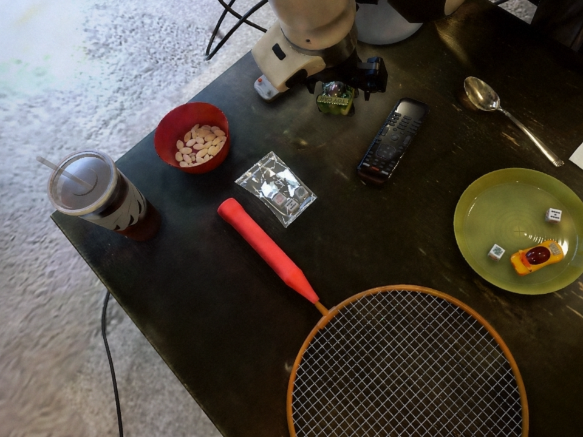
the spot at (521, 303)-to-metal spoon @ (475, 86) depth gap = 12 centimetres
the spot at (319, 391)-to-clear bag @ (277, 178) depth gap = 11 centimetres
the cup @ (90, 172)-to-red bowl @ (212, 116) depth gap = 16 centimetres
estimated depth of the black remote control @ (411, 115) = 67 centimetres
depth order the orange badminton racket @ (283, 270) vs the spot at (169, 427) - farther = the spot at (169, 427)
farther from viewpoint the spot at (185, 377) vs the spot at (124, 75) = the spot at (124, 75)
